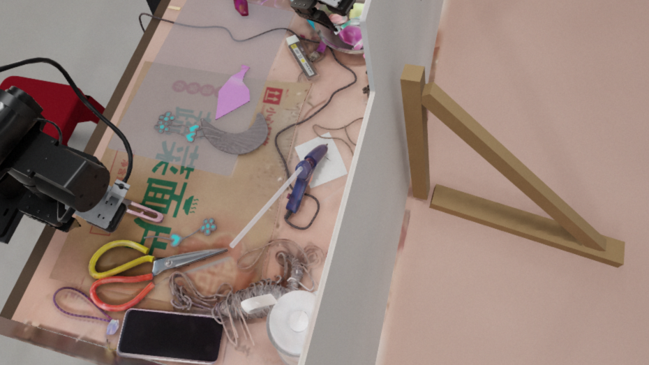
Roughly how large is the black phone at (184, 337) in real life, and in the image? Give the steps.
Physical size ≈ 16.4 cm
Opposite edges: (120, 332), (220, 341)
Apparent size = sqrt((220 - 120)^2 + (341 - 332)^2) = 100 px
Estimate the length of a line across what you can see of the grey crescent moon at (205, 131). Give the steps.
Physical size ≈ 22.0 cm
Opposite edges: (157, 131), (267, 133)
Apparent size = sqrt((267 - 157)^2 + (133 - 131)^2) = 110 px
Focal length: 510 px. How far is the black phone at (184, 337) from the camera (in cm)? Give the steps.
Depth = focal length * physical size / apparent size = 510 * 16.4 / 100 = 83.6 cm
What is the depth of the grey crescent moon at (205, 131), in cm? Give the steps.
Depth = focal length * physical size / apparent size = 510 * 22.0 / 110 = 102.0 cm
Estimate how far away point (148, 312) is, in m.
0.842
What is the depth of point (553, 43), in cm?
109.9
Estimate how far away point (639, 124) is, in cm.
99.3
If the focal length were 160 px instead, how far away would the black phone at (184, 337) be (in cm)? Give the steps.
Depth = focal length * physical size / apparent size = 160 * 16.4 / 100 = 26.2 cm
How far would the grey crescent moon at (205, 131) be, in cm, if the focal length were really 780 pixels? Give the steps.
Depth = focal length * physical size / apparent size = 780 * 22.0 / 110 = 156.0 cm
